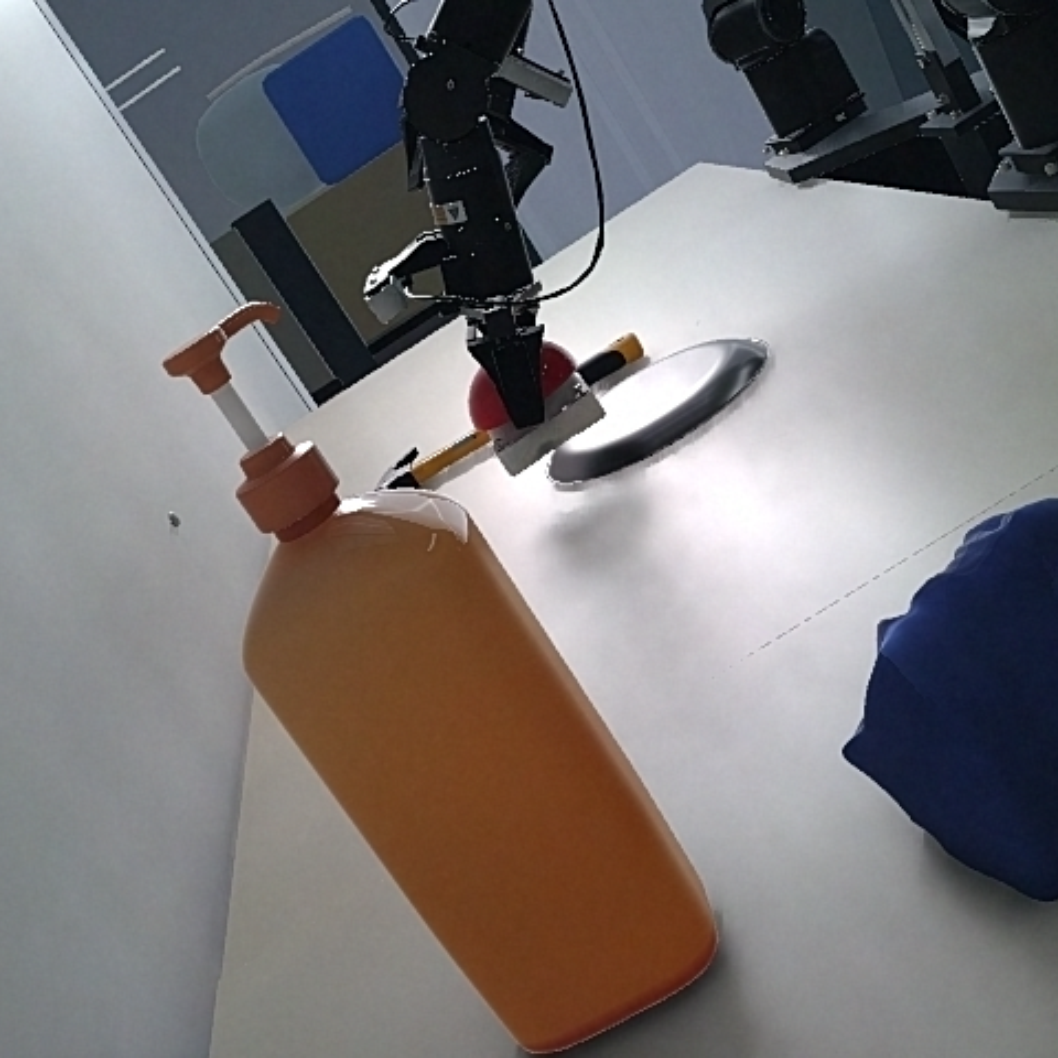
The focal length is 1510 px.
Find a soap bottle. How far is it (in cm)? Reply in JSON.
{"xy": [516, 838], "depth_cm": 53.7}
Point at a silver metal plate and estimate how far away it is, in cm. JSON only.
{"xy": [629, 439], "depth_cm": 112.7}
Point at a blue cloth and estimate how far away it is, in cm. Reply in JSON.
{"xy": [997, 655], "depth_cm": 50.1}
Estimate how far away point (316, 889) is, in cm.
81.4
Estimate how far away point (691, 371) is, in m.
1.174
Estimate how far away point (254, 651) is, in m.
0.520
